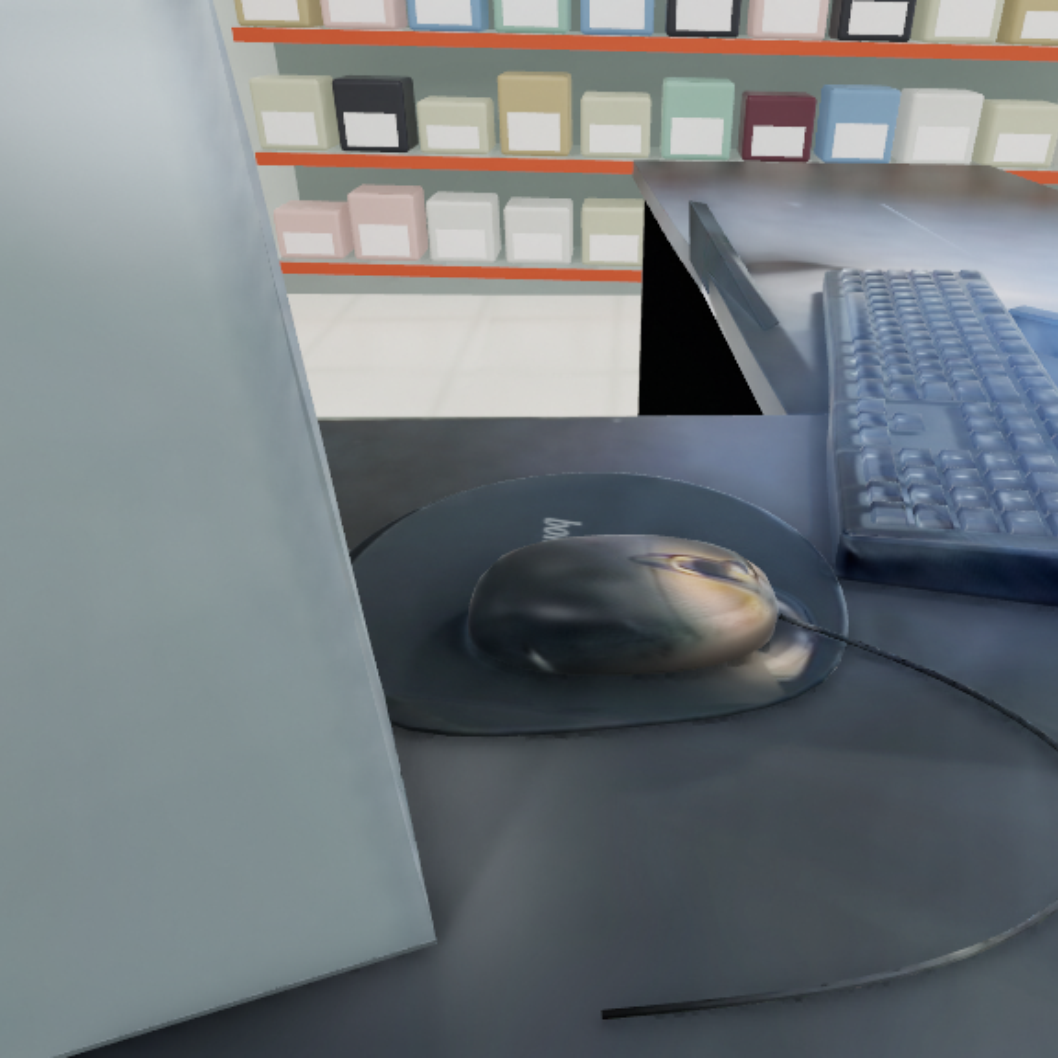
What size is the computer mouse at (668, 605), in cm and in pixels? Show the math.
Actual size: about 11.1 cm
Opposite edges: (470, 605), (778, 605)
Size in the image = 778 - 470 = 308 px
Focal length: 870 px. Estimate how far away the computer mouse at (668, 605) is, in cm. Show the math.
Distance from the camera = focal length * actual size / size in the image = 870 * 11.1 / 308 = 31.4 cm
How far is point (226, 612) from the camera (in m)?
0.167
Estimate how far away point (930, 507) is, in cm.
36.2
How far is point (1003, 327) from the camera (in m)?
0.568
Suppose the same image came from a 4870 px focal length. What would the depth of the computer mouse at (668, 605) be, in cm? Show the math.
Distance from the camera = focal length * actual size / size in the image = 4870 * 11.1 / 308 = 175.5 cm
